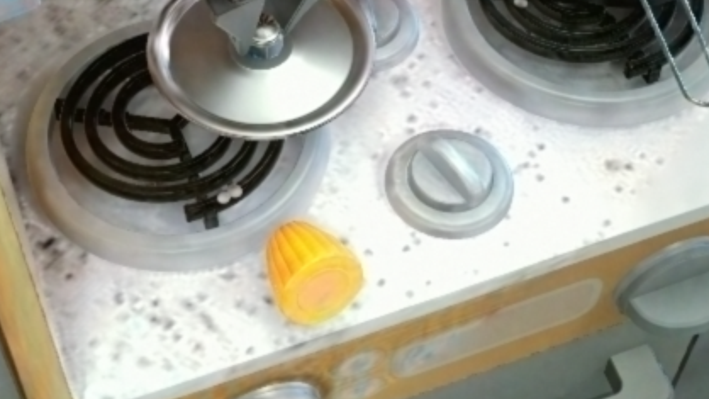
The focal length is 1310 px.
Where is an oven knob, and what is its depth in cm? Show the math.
Location: (686, 284)
Edge pixels: (668, 258), (668, 337)
Size in the image = 337 - 258 = 79 px
Physical size ≈ 3.6 cm
Distance from the camera = focal length · physical size / size in the image = 1310 · 3.6 / 79 = 59.7 cm
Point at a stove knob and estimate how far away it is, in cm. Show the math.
Location: (462, 180)
Edge pixels: (408, 164), (491, 185)
Size in the image = √((491 - 408)² + (185 - 164)²) = 86 px
Physical size ≈ 3.5 cm
Distance from the camera = focal length · physical size / size in the image = 1310 · 3.5 / 86 = 53.3 cm
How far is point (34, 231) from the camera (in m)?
0.565
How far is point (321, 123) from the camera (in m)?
0.529
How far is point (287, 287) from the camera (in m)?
0.504
